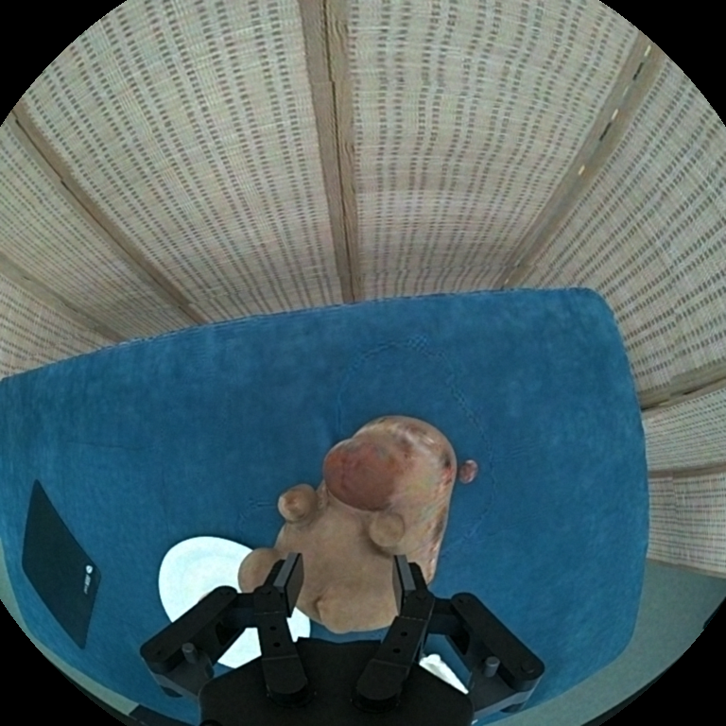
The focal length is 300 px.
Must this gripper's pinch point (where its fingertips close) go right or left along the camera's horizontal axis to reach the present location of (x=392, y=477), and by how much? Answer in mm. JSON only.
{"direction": "right", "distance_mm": 29}

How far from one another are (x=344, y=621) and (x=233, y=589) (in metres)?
0.107

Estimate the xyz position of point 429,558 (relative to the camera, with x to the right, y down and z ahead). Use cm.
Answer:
(5.6, 16.3, 20.8)

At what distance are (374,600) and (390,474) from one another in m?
0.104

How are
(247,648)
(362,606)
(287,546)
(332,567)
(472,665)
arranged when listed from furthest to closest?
(247,648) → (287,546) → (332,567) → (362,606) → (472,665)

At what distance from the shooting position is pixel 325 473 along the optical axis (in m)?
0.209

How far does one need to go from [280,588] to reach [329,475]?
9.9 cm

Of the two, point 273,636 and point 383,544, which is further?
point 383,544

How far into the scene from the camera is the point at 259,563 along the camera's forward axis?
18.3cm

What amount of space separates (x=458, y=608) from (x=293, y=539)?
6.51 inches

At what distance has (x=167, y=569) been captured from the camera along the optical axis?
0.850ft

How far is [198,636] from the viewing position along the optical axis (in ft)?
0.213

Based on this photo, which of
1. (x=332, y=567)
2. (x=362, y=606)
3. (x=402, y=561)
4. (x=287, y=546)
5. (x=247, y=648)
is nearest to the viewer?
(x=402, y=561)

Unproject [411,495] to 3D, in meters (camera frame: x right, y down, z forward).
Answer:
(0.036, 0.098, 0.204)

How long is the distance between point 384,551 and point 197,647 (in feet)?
0.520

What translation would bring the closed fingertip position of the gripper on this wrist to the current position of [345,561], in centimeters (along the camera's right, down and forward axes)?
(-0.4, 3.3, 5.1)

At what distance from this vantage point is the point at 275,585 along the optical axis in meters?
0.108

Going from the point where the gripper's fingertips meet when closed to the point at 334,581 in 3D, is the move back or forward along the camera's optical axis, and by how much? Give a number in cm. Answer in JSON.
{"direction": "forward", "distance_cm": 4.2}

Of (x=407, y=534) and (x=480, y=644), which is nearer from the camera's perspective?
(x=480, y=644)

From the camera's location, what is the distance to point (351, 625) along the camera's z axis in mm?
155

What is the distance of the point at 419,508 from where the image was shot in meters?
0.209

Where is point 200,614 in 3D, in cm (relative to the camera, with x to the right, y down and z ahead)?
(-6.4, 10.0, 7.6)

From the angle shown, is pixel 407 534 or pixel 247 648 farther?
pixel 247 648

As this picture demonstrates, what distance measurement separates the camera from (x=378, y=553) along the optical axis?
0.638 ft

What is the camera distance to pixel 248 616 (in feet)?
0.300

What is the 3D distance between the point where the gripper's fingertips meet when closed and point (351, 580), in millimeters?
61

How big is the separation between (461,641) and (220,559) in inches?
12.53
